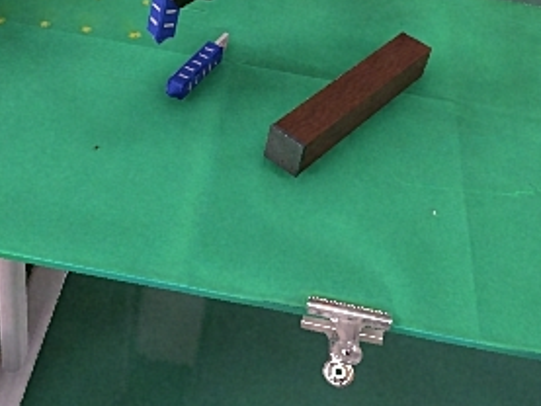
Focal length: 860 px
Input: How far into the scene is the sleeve @ (354, 108), counting from the camera? (in cm) Write numbers in words.
Output: ninety centimetres
Input: What depth does the camera see the point at (481, 250) at? (in cm) Write numbers in words.
Output: eighty-five centimetres
Input: what's the real distance the sleeve @ (354, 108) to the point at (481, 250)
(in cm) Write numbers in words.
Output: nineteen centimetres
Input: How far back from the lens is the point at (401, 186)? (in cm) Write numbers in words.
Output: ninety centimetres
Input: How far into the scene is the point at (416, 229), counting from the camera? (in cm) Write numbers in words.
Output: eighty-six centimetres
Input: What's the spatial distance between the point at (411, 172) and the point at (67, 301)? (in cm) Write numbers in words.
Output: eighty-four centimetres
